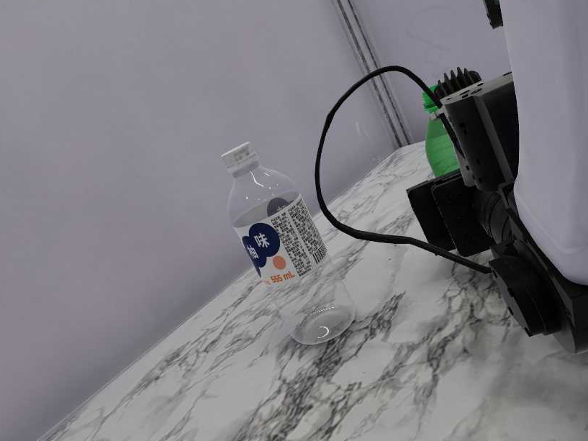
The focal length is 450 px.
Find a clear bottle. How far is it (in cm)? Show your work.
Pixel: (258, 216)
Edges: (242, 161), (331, 339)
Size in pixels = √((331 − 242)² + (339 − 161)²) = 199 px
Actual size ≈ 18.0 cm
Depth = focal length × actual size ÷ size in pixels = 450 × 18.0 ÷ 199 = 40.7 cm
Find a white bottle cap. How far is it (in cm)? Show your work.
Pixel: (236, 156)
Edges: (223, 162), (252, 147)
Size in pixels = √((252 − 223)² + (162 − 147)²) = 33 px
Actual size ≈ 2.9 cm
Depth = focal length × actual size ÷ size in pixels = 450 × 2.9 ÷ 33 = 39.5 cm
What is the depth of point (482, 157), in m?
0.262
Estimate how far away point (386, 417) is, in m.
0.299
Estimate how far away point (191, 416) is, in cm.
41.2
